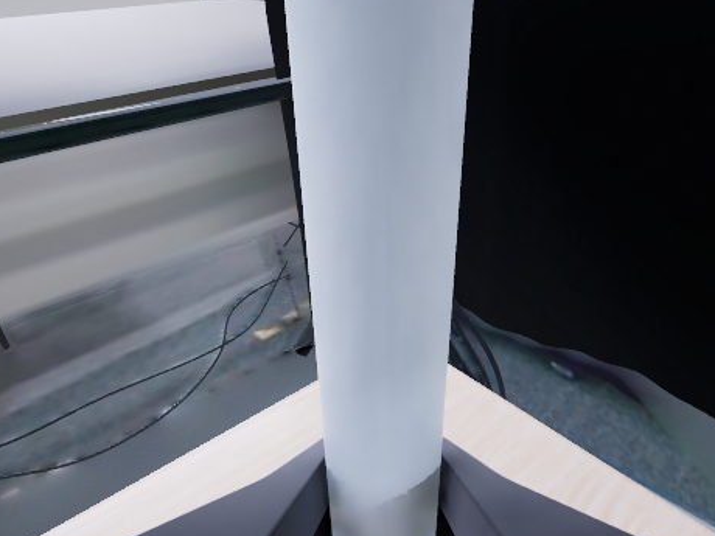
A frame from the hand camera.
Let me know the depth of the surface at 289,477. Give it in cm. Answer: I'd say 8.3 cm.
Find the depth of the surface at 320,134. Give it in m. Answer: Its depth is about 0.062 m.
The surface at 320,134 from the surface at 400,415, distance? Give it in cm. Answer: Somewhere around 4.0 cm.
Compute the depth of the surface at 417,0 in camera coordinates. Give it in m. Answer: It's about 0.054 m away.
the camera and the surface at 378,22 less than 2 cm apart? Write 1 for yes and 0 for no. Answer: 0
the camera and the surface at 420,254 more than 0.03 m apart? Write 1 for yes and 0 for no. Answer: 1
